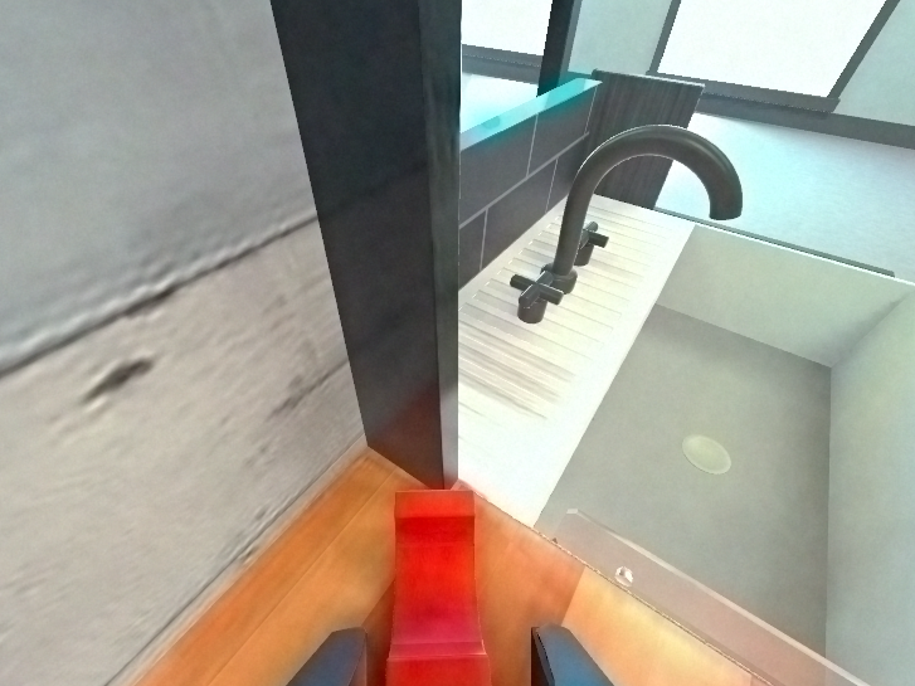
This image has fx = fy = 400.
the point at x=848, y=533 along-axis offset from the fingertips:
11.7 cm
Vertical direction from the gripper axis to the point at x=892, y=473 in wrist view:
up
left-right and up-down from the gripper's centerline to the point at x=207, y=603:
8.8 cm to the left, then 0.3 cm up
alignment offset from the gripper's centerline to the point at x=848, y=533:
24.8 cm to the right, then 1.9 cm down
